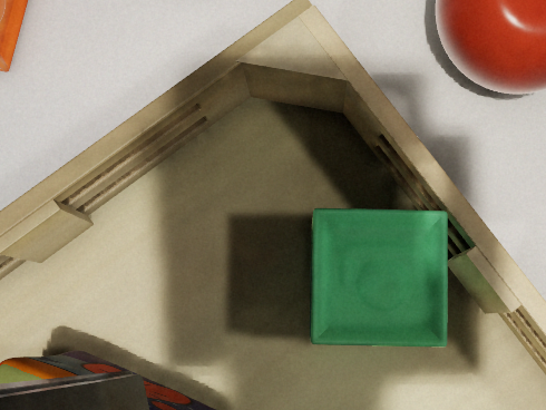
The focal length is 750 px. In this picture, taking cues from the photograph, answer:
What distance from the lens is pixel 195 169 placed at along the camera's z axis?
0.36 m

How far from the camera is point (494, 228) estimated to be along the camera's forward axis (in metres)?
0.35

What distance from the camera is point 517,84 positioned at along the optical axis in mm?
314

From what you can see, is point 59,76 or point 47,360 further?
point 59,76

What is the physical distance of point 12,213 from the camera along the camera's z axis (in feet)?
1.02

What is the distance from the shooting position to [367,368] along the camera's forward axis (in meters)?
0.34

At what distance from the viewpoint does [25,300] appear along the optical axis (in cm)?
35.4

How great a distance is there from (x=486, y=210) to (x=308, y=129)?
0.307 ft

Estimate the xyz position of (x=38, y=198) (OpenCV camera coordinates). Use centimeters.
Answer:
(-9.3, -0.2, 31.2)

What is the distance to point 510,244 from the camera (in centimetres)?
35.1

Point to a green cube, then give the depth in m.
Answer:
(379,279), 0.297 m

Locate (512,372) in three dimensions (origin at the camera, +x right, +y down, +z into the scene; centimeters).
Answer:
(11.1, 7.8, 33.6)

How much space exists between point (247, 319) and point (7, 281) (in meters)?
0.11

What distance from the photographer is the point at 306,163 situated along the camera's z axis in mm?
357

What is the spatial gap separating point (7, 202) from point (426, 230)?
0.20m

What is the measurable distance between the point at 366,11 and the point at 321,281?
0.15m
